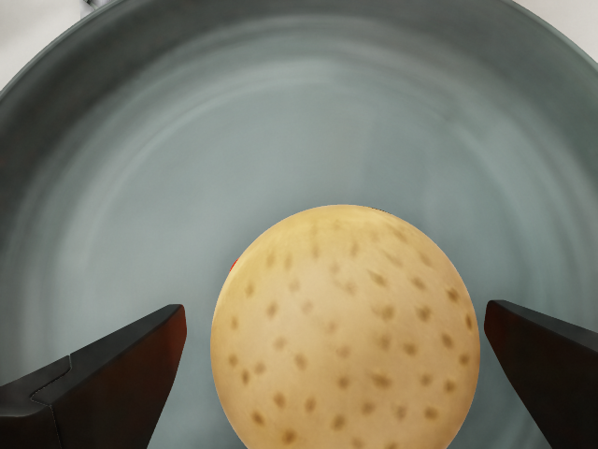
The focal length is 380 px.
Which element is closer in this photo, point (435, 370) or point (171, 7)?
point (435, 370)

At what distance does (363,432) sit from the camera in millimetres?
76

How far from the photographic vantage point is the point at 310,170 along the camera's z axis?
0.156 meters

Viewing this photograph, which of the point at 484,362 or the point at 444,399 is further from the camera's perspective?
the point at 484,362

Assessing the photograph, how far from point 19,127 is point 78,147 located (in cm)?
2.1

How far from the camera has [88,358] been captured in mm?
72

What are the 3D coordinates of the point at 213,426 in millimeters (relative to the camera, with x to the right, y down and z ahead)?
(-31, 72, 135)

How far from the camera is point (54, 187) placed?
14.8 cm

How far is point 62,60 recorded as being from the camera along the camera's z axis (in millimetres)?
134

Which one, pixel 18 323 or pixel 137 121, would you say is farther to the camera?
pixel 137 121

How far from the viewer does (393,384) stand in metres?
0.077

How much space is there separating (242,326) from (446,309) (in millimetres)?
45

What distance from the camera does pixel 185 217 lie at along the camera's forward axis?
5.95 inches

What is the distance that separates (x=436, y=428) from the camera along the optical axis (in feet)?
0.256

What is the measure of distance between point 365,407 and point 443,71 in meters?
0.142

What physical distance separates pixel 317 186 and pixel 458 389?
94 millimetres

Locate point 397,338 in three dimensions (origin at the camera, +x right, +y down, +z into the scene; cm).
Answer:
(2.1, 2.4, 7.8)

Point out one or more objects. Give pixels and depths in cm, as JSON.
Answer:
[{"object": "toy hamburger", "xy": [318, 297], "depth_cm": 8.1}]
